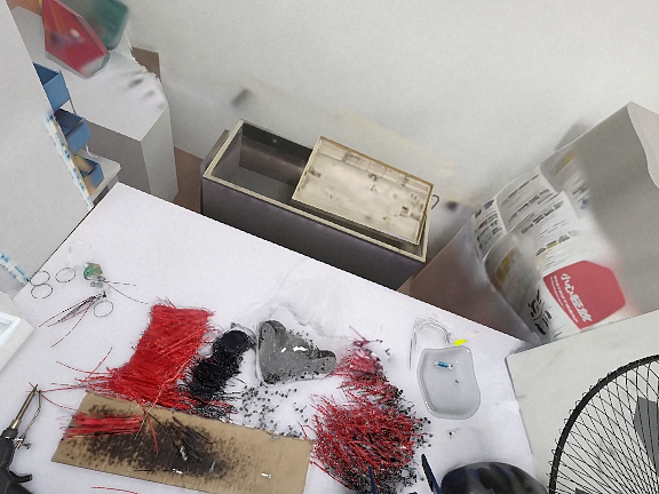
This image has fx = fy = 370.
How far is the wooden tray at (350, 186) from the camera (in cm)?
123.6
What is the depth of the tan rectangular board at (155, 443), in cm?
63.3
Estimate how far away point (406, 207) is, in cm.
125.2
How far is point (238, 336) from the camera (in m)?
0.78
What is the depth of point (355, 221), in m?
1.16
